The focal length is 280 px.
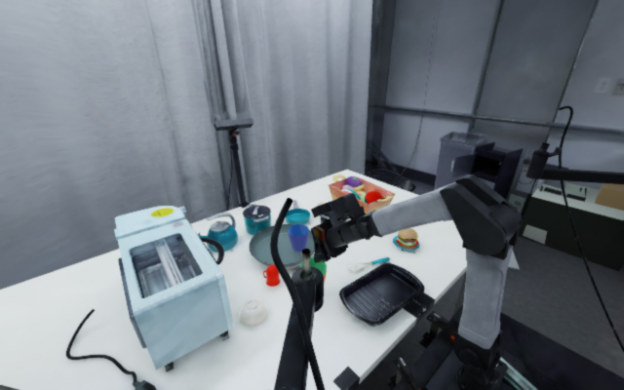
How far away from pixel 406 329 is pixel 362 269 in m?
0.243

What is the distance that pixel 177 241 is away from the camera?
31.78 inches

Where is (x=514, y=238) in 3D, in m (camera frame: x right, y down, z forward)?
(0.338, 0.073, 0.461)

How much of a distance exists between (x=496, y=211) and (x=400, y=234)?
589mm

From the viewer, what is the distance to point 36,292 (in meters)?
0.848

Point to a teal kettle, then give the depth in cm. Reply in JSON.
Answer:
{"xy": [231, 239], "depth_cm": 102.8}

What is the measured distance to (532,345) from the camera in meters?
0.709

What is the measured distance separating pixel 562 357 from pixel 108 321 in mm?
1177

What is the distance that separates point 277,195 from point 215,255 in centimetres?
52.3

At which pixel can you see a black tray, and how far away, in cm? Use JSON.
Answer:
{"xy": [394, 280], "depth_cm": 88.3}

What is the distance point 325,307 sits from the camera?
791 mm

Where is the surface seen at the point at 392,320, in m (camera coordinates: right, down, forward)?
(0.219, 0.342, 0.751)

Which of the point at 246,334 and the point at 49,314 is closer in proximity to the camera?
the point at 246,334

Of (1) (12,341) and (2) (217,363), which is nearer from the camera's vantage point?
(2) (217,363)

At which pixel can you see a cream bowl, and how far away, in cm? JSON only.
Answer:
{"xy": [250, 316], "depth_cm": 73.3}

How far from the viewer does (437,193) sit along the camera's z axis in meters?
0.487

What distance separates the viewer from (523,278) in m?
1.980

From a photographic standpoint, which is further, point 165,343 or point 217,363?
point 217,363

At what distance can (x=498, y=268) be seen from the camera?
1.465 feet

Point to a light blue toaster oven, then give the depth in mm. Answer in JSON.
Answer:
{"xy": [202, 308], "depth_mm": 624}

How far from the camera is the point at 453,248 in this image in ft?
3.397
